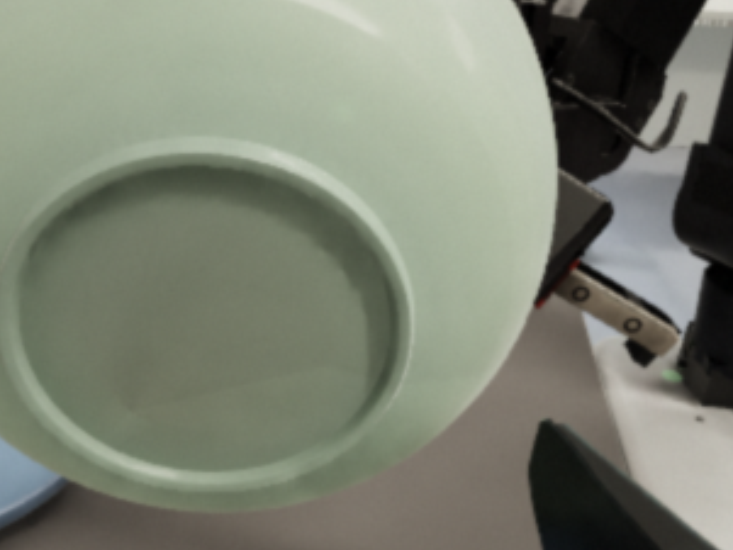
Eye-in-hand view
From this vantage point, how far off is the spot at pixel (217, 332)? 116 millimeters.
From this vantage point, how far off is the spot at pixel (573, 441)? 94 millimeters.
From this vantage point, how far off is the spot at pixel (463, 264)? 120 millimeters.
From this vantage point, how far off is the green bowl at (244, 171)? 103 millimeters.
From this vantage point, how far off is the spot at pixel (308, 344)? 118 millimeters.
From this vantage point, how far off is the spot at pixel (500, 195)? 121 millimeters.
